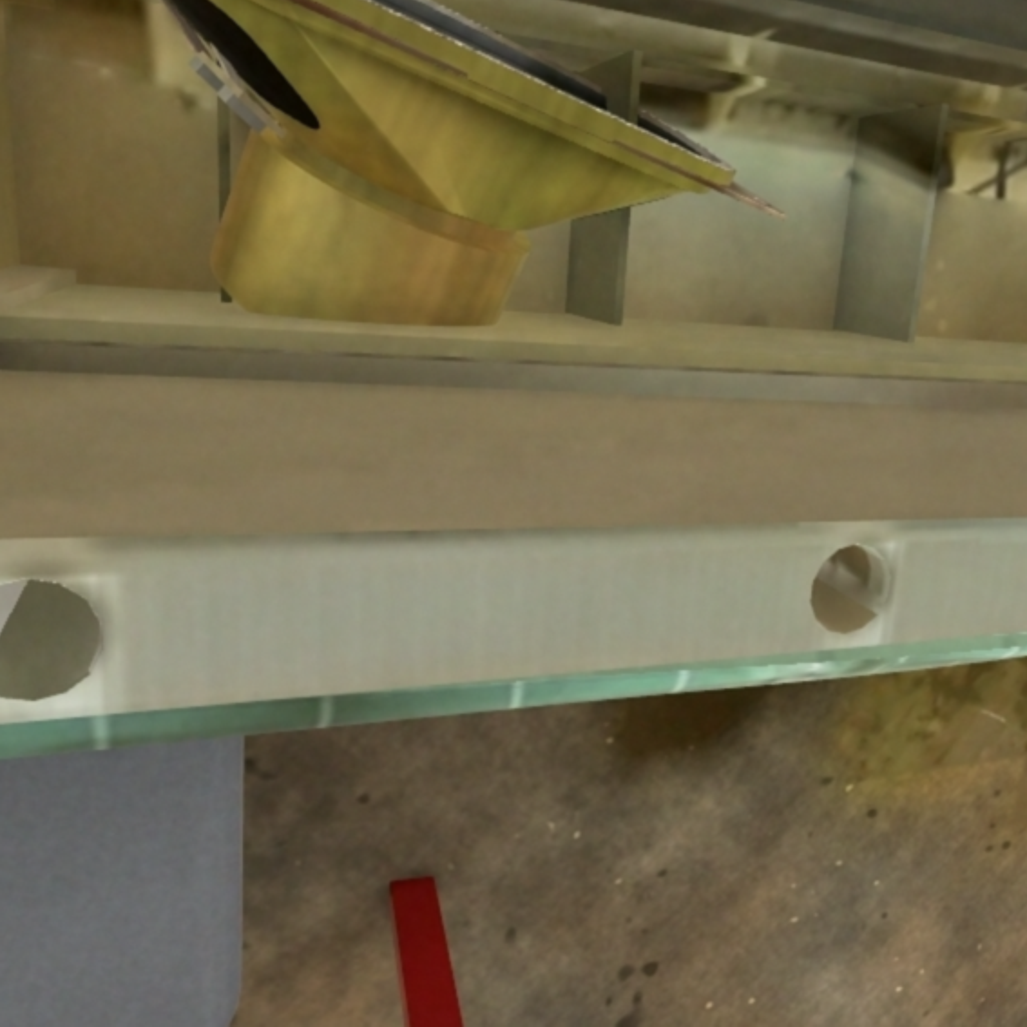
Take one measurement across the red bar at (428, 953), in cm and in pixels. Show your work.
True size ≈ 5.2 cm
Edges: (394, 958), (449, 950)
Size in the image = √((449 − 394)² + (958 − 950)²) = 56 px
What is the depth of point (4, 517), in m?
0.07
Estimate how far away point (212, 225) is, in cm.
21.9
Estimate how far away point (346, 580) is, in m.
0.08
